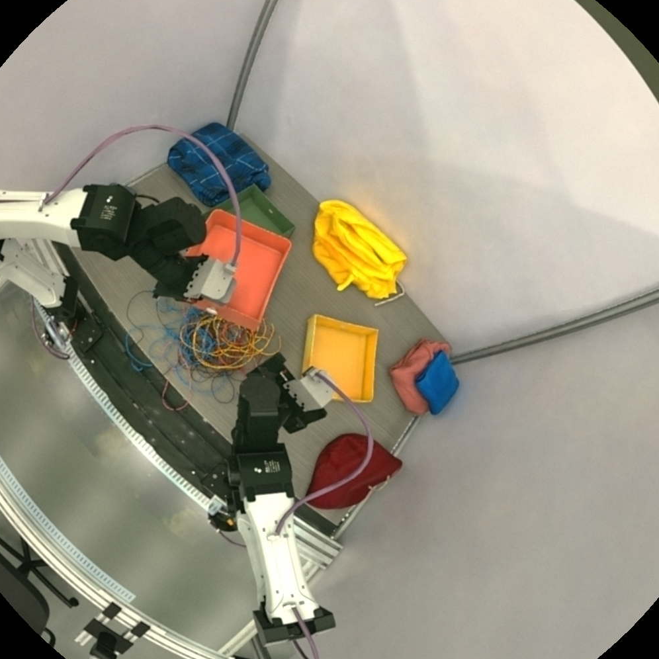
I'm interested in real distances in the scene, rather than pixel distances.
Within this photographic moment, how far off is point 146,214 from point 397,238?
0.703 metres

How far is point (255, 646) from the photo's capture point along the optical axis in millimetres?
562

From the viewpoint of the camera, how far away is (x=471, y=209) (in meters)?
0.621

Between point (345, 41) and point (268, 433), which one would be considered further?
point (345, 41)

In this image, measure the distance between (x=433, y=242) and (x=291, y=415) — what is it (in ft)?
1.970

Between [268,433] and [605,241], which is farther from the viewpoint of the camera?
[605,241]

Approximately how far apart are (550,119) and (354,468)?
3.045 ft

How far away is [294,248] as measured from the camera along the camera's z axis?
0.831m

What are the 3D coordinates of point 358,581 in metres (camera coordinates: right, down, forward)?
(0.069, 0.596, 0.506)

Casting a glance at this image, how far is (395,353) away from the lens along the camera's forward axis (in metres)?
0.886

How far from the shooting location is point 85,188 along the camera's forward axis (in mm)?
236

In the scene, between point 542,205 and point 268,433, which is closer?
point 268,433

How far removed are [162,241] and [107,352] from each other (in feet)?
1.383

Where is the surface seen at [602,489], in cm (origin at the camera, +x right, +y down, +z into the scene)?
(44.5, 26.1, 27.2)

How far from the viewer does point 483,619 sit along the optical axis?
24.9 cm

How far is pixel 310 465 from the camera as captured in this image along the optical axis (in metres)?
0.687

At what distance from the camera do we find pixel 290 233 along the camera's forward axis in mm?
804
